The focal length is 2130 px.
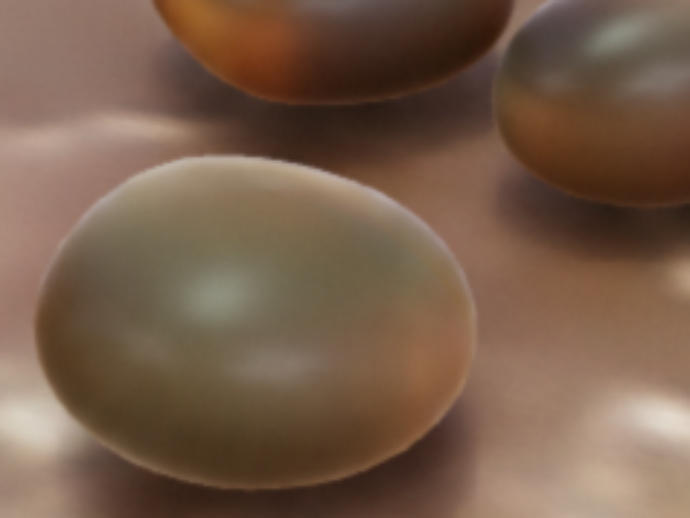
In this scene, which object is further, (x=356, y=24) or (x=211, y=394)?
(x=356, y=24)

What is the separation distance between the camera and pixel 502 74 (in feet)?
0.678

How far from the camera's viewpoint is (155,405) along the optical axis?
0.523 feet

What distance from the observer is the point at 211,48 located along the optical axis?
0.215 metres

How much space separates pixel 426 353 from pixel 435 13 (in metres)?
0.059

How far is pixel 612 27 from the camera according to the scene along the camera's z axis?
0.663 feet

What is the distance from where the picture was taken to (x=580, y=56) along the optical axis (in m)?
0.201

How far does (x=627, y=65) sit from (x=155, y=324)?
0.205 ft

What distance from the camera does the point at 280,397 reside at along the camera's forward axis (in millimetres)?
159

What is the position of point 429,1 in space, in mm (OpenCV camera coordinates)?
(9, -26, 215)

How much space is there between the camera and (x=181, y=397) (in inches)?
6.24

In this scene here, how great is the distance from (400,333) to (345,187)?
16 millimetres

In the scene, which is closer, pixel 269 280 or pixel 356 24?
pixel 269 280

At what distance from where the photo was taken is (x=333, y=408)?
0.527 feet

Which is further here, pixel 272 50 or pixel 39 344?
pixel 272 50

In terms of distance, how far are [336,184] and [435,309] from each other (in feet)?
0.048

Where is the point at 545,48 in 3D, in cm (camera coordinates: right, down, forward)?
(1.9, -2.0, 20.3)

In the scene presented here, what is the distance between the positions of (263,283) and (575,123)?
51mm

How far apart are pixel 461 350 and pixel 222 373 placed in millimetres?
22

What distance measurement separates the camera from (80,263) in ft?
0.544

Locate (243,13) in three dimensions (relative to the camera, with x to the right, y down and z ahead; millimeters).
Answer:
(-10, -25, 211)
